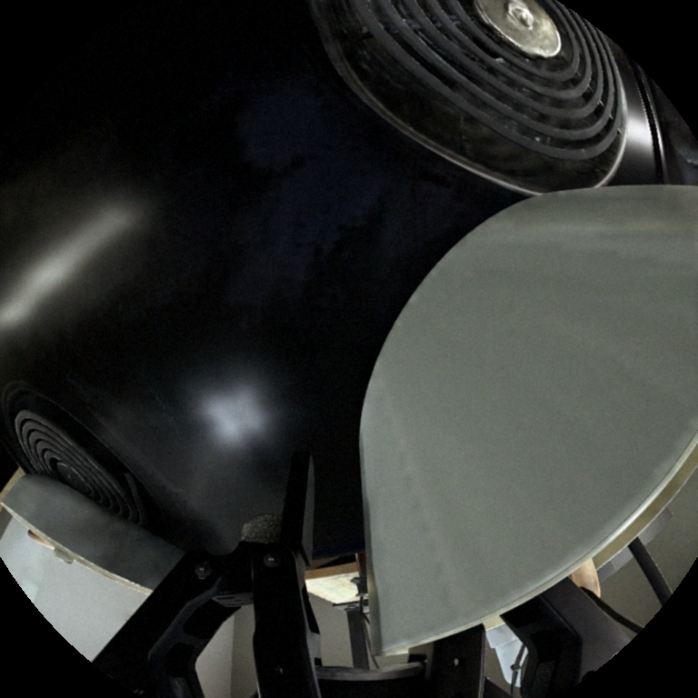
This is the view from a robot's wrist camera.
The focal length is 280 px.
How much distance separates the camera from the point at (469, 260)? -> About 72 mm from the camera.
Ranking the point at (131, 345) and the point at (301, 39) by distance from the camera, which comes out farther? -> The point at (131, 345), by depth.
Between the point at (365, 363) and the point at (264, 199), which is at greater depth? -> The point at (365, 363), by depth.
